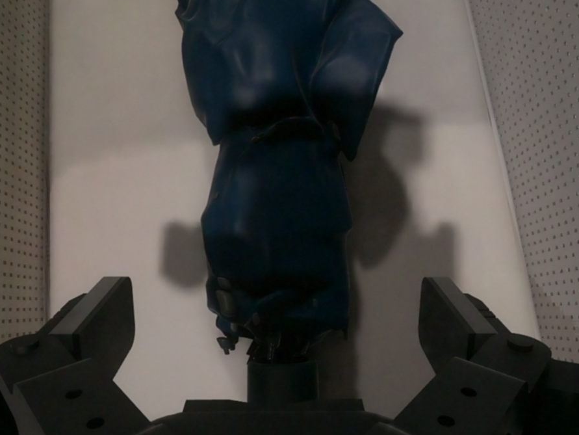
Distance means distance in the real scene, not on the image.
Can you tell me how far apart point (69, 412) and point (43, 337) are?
0.121ft

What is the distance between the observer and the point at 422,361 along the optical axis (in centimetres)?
25.7

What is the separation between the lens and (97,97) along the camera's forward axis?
0.285 m

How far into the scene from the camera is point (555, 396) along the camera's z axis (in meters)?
0.096

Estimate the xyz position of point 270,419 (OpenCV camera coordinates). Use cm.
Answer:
(-0.3, 3.3, 8.0)

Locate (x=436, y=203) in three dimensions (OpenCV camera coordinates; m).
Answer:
(0.083, -0.008, 0.275)

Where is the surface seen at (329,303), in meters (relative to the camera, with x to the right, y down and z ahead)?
(0.018, 0.039, 0.223)

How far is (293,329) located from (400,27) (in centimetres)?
19.5

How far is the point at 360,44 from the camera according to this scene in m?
0.223

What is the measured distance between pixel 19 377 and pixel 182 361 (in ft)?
0.563

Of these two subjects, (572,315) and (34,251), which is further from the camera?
(34,251)

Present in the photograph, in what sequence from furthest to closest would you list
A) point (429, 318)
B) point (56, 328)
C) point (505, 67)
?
point (505, 67)
point (429, 318)
point (56, 328)

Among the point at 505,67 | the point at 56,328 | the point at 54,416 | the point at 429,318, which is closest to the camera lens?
the point at 54,416

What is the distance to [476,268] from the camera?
268 mm

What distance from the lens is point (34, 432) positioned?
0.242 feet

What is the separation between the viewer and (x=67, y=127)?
0.281 metres

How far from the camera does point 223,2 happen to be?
8.78 inches

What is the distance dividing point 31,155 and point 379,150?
0.191 metres

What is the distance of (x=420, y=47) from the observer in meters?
0.296

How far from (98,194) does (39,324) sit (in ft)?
0.240

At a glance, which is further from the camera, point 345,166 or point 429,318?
point 345,166

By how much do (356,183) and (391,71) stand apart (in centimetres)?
7.4

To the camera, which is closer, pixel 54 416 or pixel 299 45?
pixel 54 416
